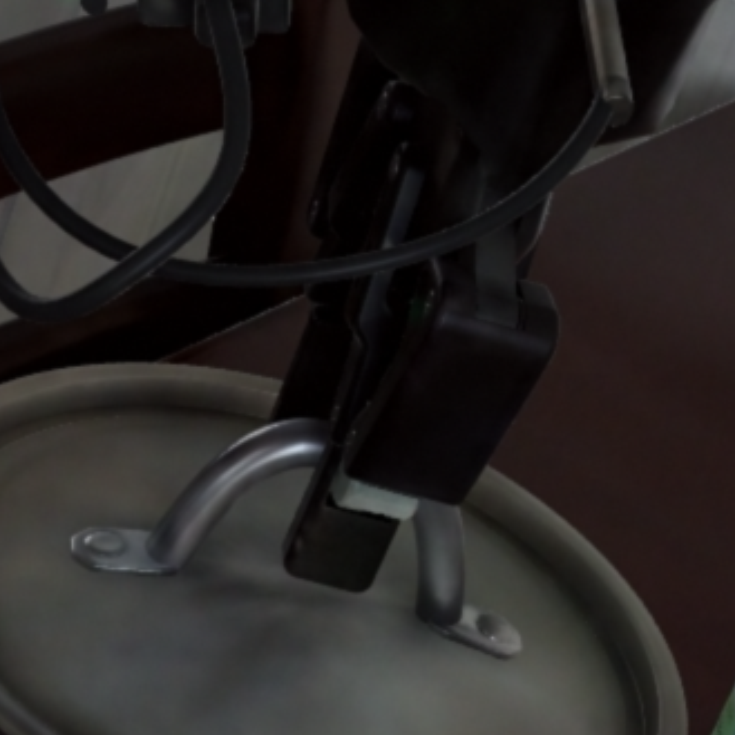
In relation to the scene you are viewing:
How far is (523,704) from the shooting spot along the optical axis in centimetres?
106.8

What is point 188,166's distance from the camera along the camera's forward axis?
1737mm

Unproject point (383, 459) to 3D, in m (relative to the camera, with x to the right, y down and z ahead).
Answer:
(0.003, 0.019, 0.982)

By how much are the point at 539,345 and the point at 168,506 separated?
157mm

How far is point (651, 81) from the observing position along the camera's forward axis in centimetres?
97.0

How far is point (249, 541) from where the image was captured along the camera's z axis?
1078mm

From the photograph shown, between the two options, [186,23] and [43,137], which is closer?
[186,23]

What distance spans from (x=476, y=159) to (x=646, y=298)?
0.470 metres

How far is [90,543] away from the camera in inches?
41.68

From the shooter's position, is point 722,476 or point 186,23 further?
point 722,476

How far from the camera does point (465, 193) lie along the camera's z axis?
969mm

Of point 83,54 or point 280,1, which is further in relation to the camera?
point 83,54

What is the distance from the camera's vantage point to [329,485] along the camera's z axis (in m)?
1.020

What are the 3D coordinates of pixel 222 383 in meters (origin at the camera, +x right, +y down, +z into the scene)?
(-0.036, 0.004, 1.145)

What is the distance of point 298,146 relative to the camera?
1.415 meters

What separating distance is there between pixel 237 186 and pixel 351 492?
1.427 ft

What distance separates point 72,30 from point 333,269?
1.545ft
